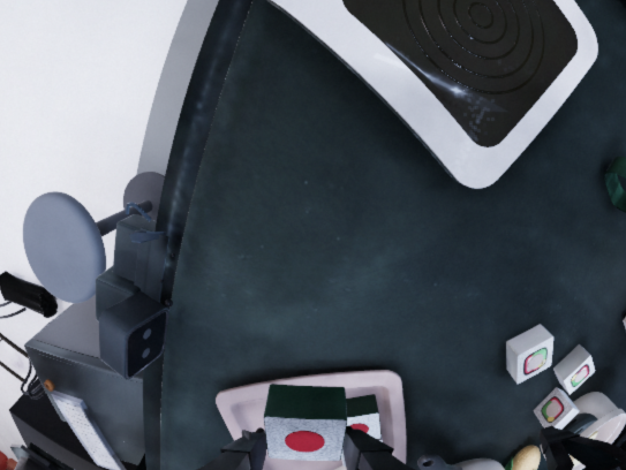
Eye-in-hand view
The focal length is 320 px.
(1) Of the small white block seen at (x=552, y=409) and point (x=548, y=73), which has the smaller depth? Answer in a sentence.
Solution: Point (x=548, y=73) sits closer.
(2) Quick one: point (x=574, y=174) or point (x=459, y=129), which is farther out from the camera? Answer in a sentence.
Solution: Point (x=574, y=174) is the farther one.
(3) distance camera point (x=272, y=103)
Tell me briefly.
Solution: Estimated at 171 mm.
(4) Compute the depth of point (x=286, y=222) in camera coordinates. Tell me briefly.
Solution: Roughly 192 mm.
